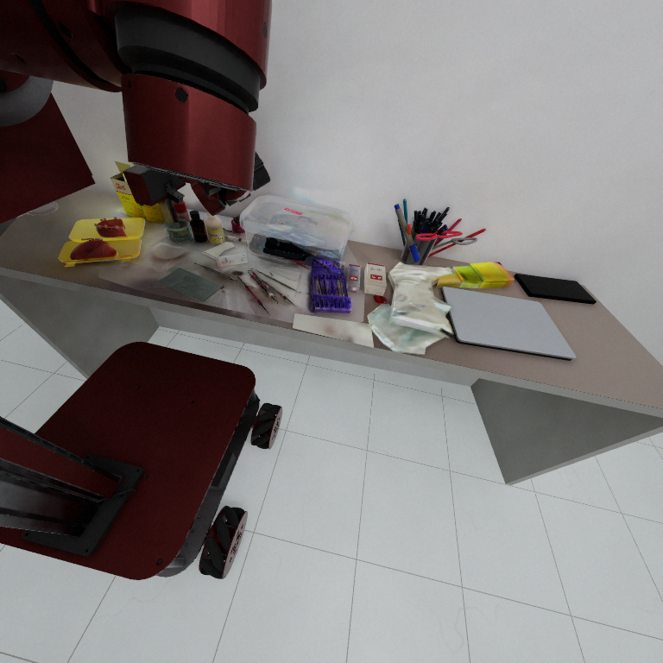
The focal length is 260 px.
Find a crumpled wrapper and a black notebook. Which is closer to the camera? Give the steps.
Crumpled wrapper: pixel (421, 301), depth ≈ 69.1 cm
Black notebook: pixel (533, 282), depth ≈ 87.2 cm
Comparison: 69.1 < 87.2
Answer: crumpled wrapper
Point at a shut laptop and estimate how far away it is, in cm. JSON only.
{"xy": [508, 317], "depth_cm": 73.0}
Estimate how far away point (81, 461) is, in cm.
54.3
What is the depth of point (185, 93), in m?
0.152
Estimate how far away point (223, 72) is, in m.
0.156
